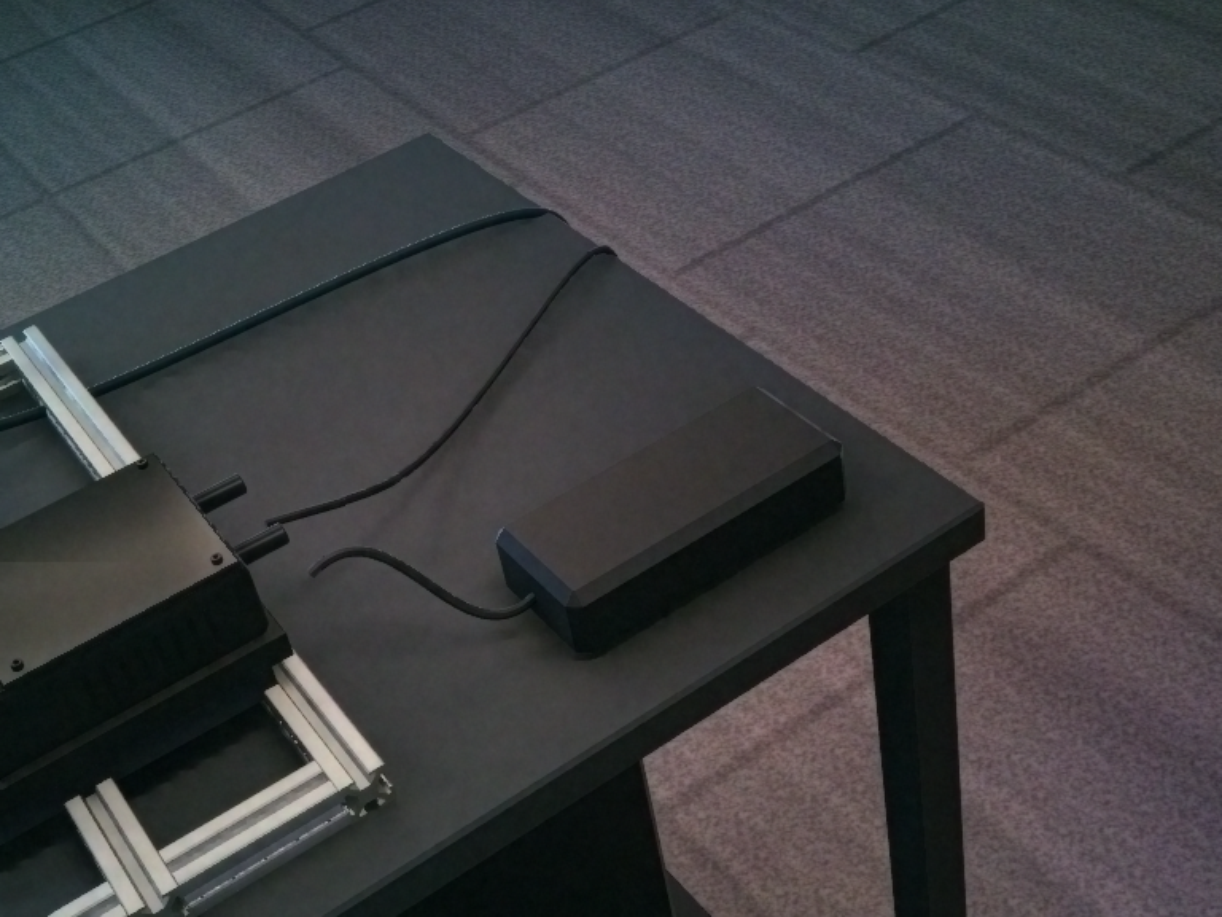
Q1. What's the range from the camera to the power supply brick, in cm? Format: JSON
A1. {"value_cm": 75.8}

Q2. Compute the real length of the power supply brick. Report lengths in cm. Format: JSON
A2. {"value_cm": 14.0}

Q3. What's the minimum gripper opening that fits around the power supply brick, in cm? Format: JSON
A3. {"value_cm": 6.5}

